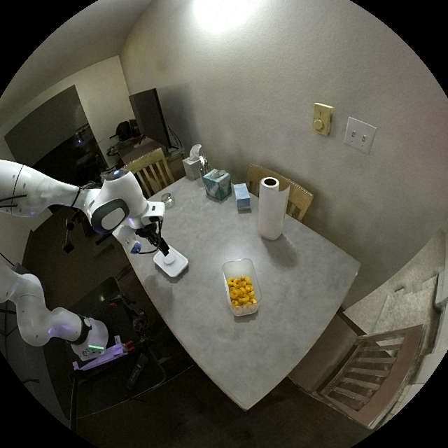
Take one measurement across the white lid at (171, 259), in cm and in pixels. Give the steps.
Actual span ≈ 10.5 cm
Opposite edges: (162, 269), (179, 252)
Span in the image = √((179 - 162)² + (269 - 252)²) = 24 px
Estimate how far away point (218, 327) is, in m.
0.56
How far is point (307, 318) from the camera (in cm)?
52.7
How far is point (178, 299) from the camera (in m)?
0.64
